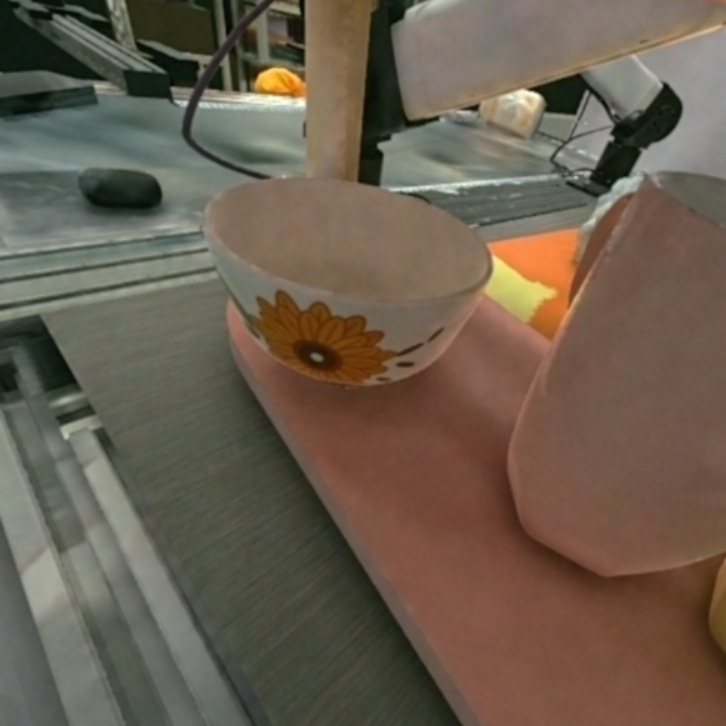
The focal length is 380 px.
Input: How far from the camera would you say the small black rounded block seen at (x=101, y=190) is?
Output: 14.3 in.
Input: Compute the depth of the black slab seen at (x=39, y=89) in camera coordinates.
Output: 21.7 in.
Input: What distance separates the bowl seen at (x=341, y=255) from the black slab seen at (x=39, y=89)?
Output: 21.2 in.
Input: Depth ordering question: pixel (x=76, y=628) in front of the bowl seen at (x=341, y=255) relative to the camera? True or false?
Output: True.
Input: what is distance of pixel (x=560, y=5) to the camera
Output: 9.6 in.
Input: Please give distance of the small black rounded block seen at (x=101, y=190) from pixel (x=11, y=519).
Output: 10.8 in.
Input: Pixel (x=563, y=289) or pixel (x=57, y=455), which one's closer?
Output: Pixel (x=57, y=455).
